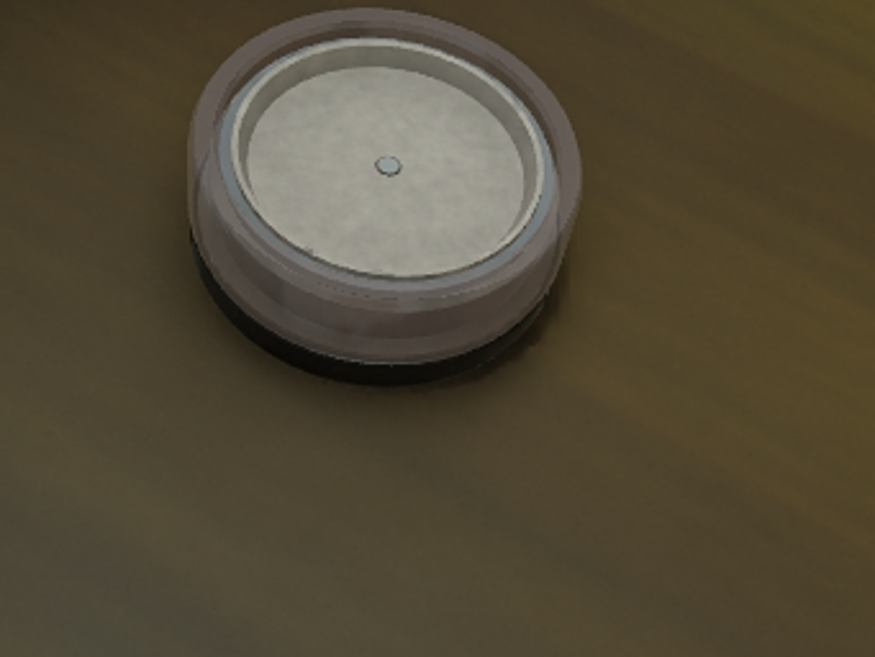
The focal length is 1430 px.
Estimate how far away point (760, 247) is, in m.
0.248
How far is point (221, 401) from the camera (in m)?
0.208
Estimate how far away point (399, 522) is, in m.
0.203
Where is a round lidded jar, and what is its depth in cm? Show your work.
Position in the image: (322, 155)
Opposite edges: (187, 197), (582, 197)
Apparent size = 582 − 187 = 395 px
Physical size ≈ 5.7 cm
Depth = focal length × physical size / apparent size = 1430 × 5.7 / 395 = 20.6 cm
